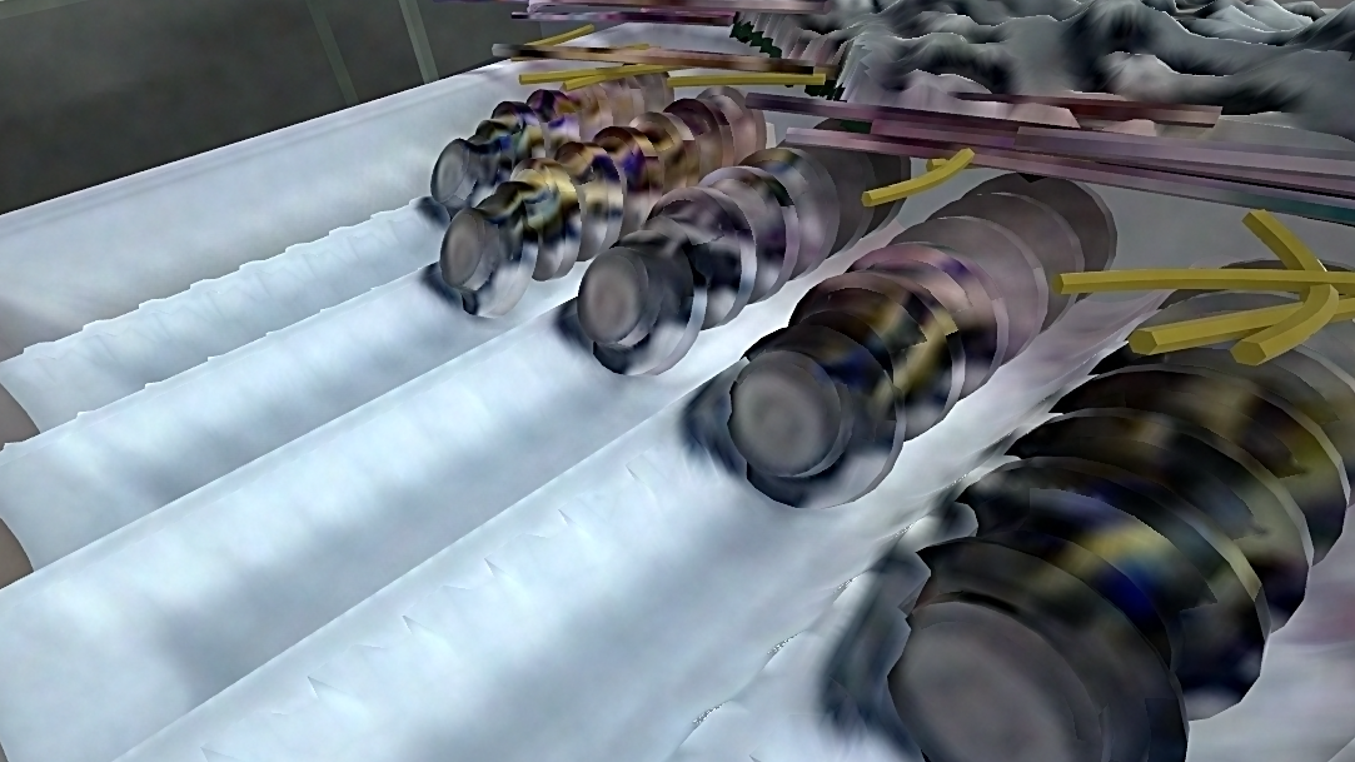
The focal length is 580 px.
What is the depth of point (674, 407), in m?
0.079
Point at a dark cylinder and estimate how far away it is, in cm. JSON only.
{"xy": [822, 387], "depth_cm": 7.0}
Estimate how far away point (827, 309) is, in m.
0.078
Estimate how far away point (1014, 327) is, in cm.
8.1
